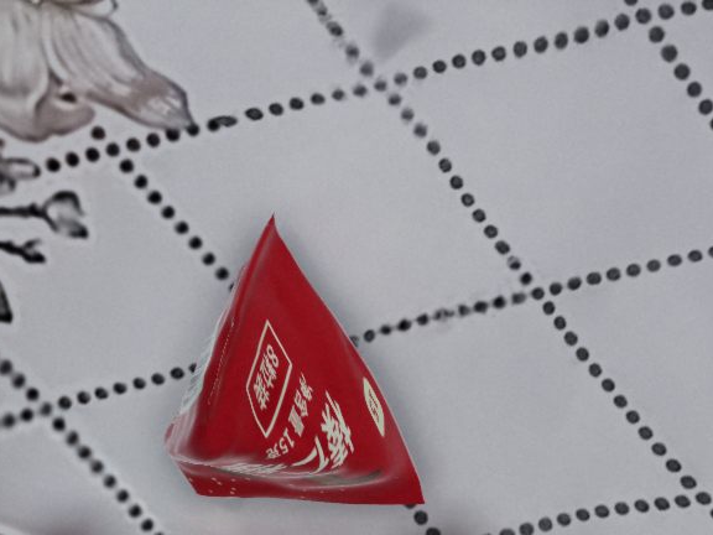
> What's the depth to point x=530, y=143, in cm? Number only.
13.7
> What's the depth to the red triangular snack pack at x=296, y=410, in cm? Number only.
10.7
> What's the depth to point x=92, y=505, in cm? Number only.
13.9
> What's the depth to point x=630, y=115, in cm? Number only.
13.7
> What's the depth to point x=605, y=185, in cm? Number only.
14.0
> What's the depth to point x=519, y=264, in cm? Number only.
14.1
